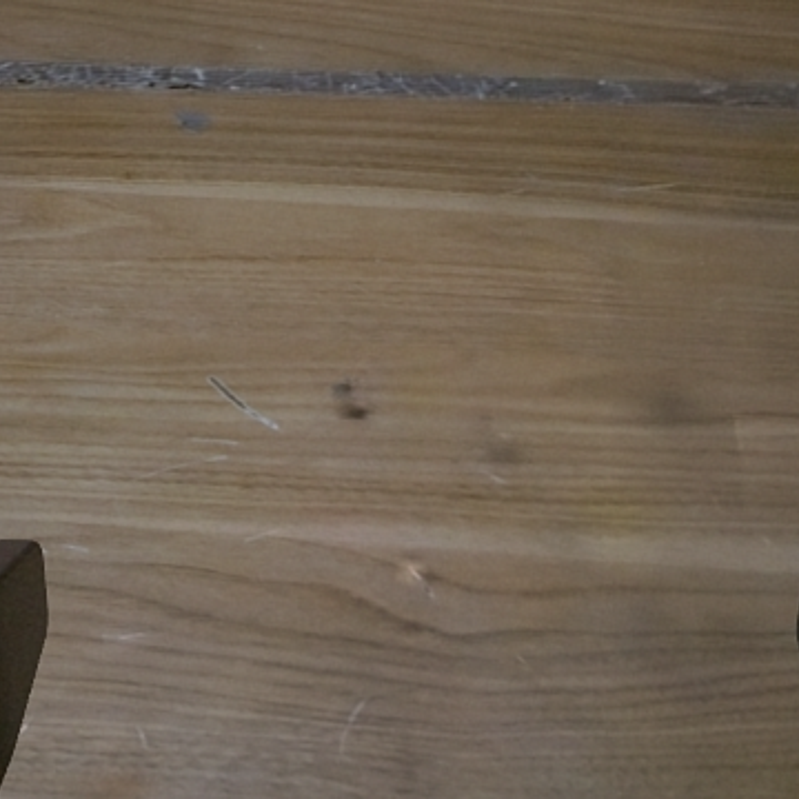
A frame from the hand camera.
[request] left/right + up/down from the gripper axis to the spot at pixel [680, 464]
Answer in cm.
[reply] right: 12.2cm / down: 10.9cm
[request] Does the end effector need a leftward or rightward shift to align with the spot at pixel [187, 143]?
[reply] left
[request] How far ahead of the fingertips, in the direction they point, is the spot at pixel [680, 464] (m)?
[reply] approximately 0.292m
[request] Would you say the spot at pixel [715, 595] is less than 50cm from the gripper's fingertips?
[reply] yes
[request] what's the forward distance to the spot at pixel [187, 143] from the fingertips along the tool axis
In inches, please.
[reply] approximately 17.4in
